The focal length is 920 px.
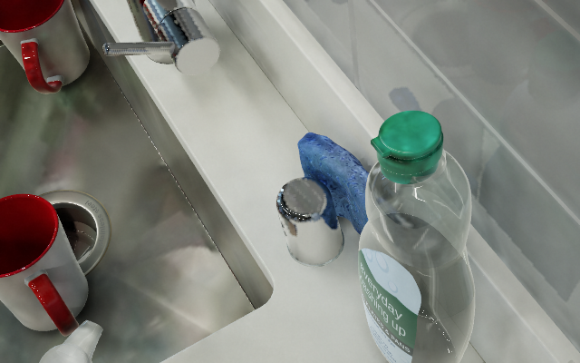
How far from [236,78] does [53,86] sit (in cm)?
28.2

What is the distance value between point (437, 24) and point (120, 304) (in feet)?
1.650

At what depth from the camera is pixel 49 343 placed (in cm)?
84.9

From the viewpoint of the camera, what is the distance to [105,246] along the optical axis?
906 mm

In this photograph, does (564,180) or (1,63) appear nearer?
(564,180)

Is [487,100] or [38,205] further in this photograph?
[38,205]

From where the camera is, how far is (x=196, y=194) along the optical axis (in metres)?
0.841

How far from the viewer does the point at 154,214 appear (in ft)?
2.997

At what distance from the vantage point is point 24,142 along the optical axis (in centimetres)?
99.3

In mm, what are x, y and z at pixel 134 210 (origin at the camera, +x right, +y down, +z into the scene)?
(-157, 29, 923)

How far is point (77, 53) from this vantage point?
3.304 ft

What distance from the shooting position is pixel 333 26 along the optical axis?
60.7cm

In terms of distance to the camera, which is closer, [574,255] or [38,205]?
[574,255]

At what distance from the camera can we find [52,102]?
102.0 centimetres

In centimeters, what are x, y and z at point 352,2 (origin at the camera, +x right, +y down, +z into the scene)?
(3.8, -10.8, 55.4)

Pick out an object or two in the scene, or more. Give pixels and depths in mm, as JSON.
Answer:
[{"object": "tap handle", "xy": [201, 54], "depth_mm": 709}, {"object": "dish soap bottle", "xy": [411, 292], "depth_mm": 504}]

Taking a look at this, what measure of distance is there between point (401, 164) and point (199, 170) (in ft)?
1.084

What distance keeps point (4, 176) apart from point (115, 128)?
12.8 centimetres
